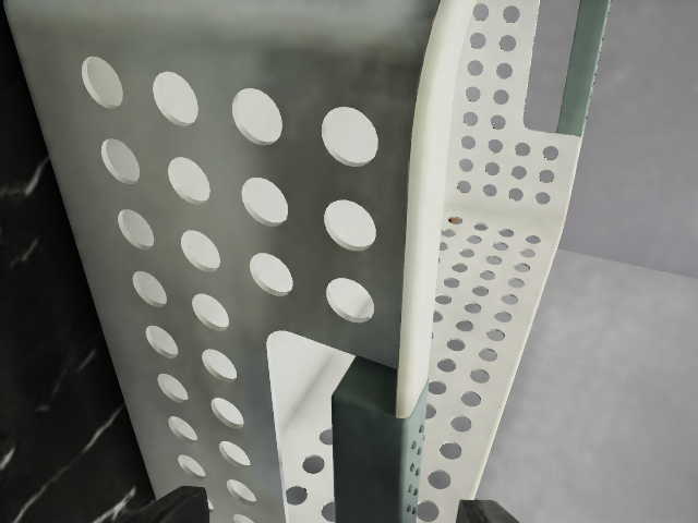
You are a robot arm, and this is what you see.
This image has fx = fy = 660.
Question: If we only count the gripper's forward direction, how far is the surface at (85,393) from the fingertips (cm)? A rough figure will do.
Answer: 2 centimetres

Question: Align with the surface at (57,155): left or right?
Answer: left

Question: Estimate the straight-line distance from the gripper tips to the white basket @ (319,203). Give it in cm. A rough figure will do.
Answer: 6 centimetres

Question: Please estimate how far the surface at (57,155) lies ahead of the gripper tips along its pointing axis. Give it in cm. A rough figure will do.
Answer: 3 centimetres

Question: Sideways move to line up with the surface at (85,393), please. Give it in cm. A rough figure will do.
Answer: left by 6 centimetres

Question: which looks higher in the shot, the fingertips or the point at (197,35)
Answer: the point at (197,35)

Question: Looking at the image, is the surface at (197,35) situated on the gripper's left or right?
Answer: left

